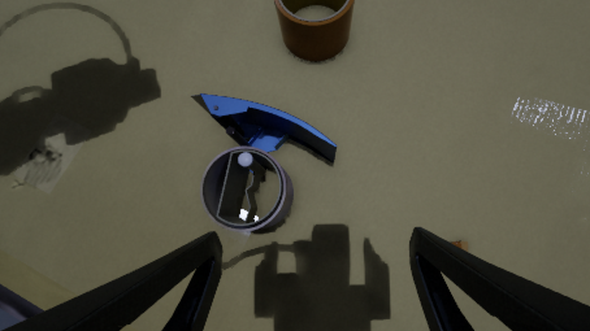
| the spot at pixel (419,104) left/right of gripper | right |
| the blue curved panel at (247,120) left-right offset relative to the gripper (cm) | left 8.0 |
| the pale hollow cylinder at (212,192) L/R of the fingertips | left |
